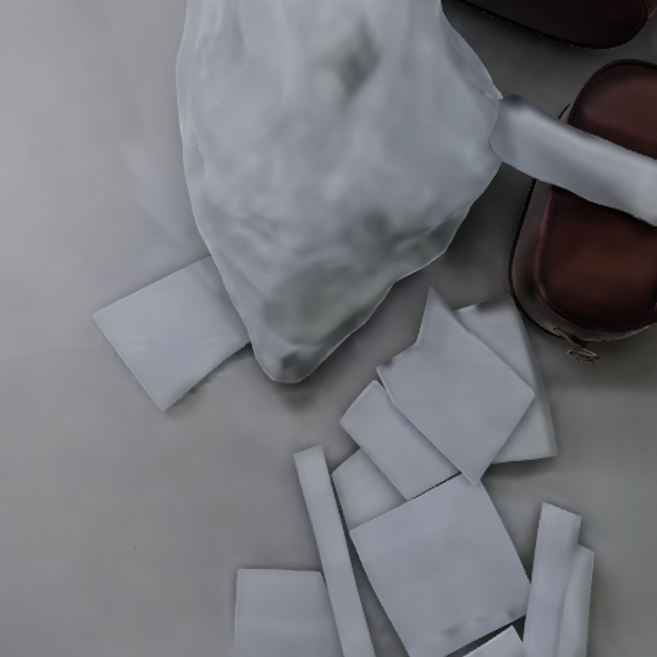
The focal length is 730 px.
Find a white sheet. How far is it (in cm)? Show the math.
Pixel: (167, 316)
Edges: (150, 283), (199, 381)
Size in pixels = sqrt((199 - 150)^2 + (381 - 283)^2) = 110 px
Actual size ≈ 10.9 cm
Distance from the camera = focal length * actual size / size in pixels = 730 * 10.9 / 110 = 72.3 cm
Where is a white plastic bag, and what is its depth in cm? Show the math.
Pixel: (375, 130)
Edges: (185, 179), (492, 179)
Size in pixels = 492 - 185 = 307 px
Actual size ≈ 26.3 cm
Distance from the camera = focal length * actual size / size in pixels = 730 * 26.3 / 307 = 62.5 cm
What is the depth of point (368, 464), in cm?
66.9
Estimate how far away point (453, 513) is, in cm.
63.5
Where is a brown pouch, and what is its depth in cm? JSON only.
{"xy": [592, 202], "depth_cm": 58.7}
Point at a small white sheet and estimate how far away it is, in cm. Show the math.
Pixel: (480, 401)
Edges: (413, 425), (489, 350)
Size in pixels = sqrt((489 - 413)^2 + (425 - 350)^2) = 107 px
Actual size ≈ 9.3 cm
Distance from the camera = focal length * actual size / size in pixels = 730 * 9.3 / 107 = 63.4 cm
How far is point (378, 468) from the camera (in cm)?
66.6
